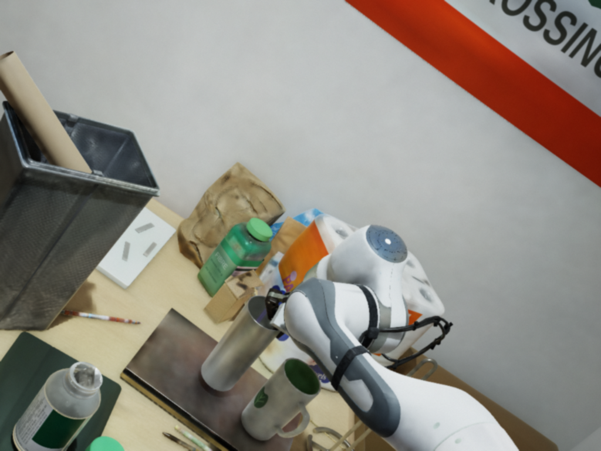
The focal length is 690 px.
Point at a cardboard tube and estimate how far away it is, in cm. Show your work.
Pixel: (34, 100)
Edge pixels: (25, 127), (52, 110)
Size in pixels = √((52 − 25)² + (127 − 110)²) = 32 px
Real size ≈ 4.4 cm
Depth = focal length × real size / size in pixels = 690 × 4.4 / 32 = 94.9 cm
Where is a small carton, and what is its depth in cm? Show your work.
Pixel: (239, 287)
Edge pixels: (208, 316), (256, 274)
Size in pixels = √((256 − 208)² + (316 − 274)²) = 64 px
Real size ≈ 14.0 cm
Depth = focal length × real size / size in pixels = 690 × 14.0 / 64 = 150.9 cm
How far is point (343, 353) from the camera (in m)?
0.864
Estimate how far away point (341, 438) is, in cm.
139.7
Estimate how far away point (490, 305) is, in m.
1.817
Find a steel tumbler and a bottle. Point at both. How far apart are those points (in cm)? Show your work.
Steel tumbler: at (241, 347), depth ≈ 122.6 cm
Bottle: at (47, 428), depth ≈ 94.9 cm
Gap across the image ≈ 25.0 cm
Depth gap = 122.6 − 94.9 = 27.7 cm
Total distance = √(gap across the image² + depth gap²) = √(25.0² + 27.7²) = 37.3 cm
